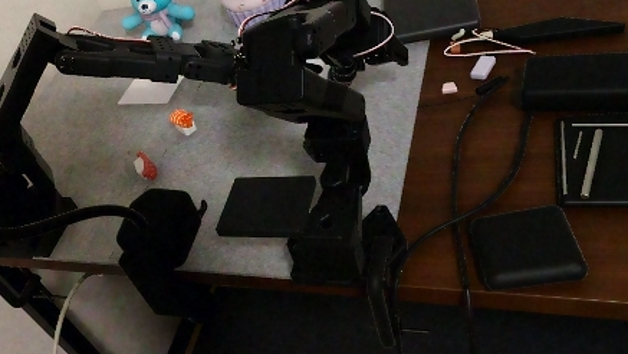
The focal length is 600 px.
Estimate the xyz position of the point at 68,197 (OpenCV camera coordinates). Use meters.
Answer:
(-0.297, 0.024, 0.694)

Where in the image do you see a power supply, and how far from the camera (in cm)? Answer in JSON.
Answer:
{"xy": [556, 84], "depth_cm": 63.1}

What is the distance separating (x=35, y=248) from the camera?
641 millimetres

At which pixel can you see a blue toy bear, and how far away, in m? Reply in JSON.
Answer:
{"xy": [171, 15], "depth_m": 0.929}

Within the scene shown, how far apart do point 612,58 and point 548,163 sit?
129mm

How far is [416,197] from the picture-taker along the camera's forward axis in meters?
0.603

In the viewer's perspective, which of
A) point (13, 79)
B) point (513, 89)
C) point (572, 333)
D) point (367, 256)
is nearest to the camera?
point (367, 256)

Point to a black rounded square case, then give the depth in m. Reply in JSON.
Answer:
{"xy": [530, 235], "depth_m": 0.518}

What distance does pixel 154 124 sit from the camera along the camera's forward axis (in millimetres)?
795

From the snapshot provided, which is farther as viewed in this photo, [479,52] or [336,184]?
[479,52]

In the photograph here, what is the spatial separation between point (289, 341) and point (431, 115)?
2.655 feet

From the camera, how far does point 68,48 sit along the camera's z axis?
0.597 meters

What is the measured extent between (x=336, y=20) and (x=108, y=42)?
0.949 ft

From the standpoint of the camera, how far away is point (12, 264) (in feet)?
2.274

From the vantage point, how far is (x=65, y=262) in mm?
656

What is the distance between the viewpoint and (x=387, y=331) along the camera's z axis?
0.544 m

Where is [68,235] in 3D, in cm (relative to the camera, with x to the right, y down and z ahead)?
(-29.0, 6.8, 67.4)

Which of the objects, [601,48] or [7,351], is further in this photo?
[7,351]

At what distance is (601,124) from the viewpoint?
60.2 centimetres

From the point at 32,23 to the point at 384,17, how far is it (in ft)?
1.141
